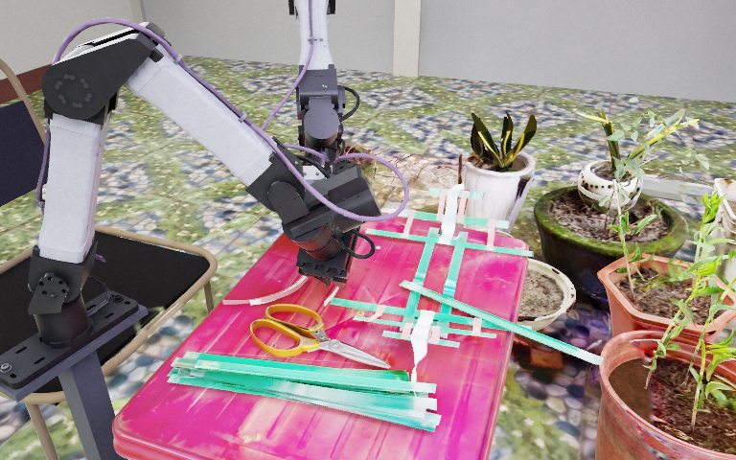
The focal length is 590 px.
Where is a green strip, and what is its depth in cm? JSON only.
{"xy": [315, 390], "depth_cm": 75.2}
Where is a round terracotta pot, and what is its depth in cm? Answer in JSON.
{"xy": [653, 418], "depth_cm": 113.5}
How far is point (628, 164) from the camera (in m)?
1.583
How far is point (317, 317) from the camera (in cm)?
88.6
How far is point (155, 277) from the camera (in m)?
1.278
